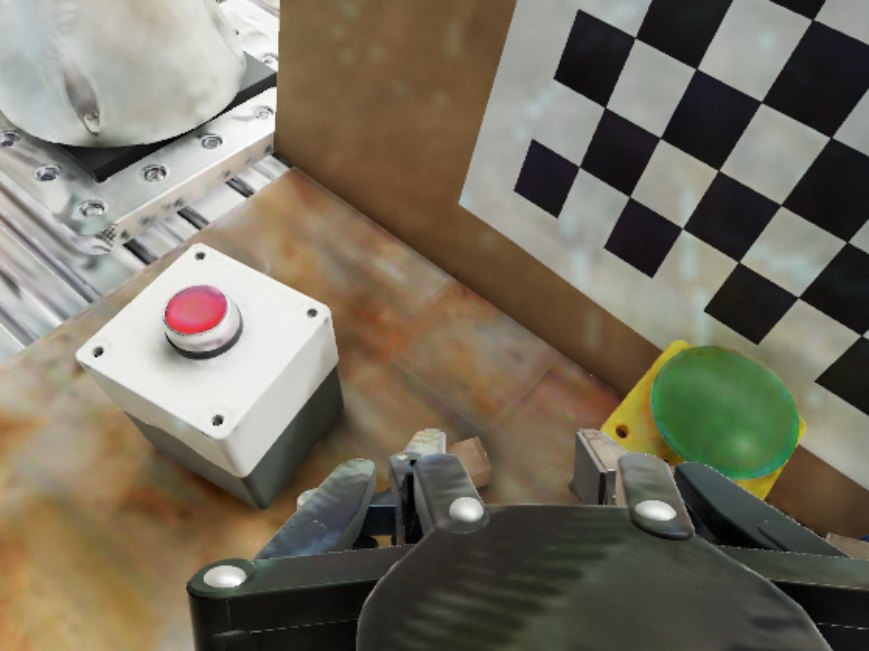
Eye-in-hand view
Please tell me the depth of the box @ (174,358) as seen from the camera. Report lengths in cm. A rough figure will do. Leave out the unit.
24
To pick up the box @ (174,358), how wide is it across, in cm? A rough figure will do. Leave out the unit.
11
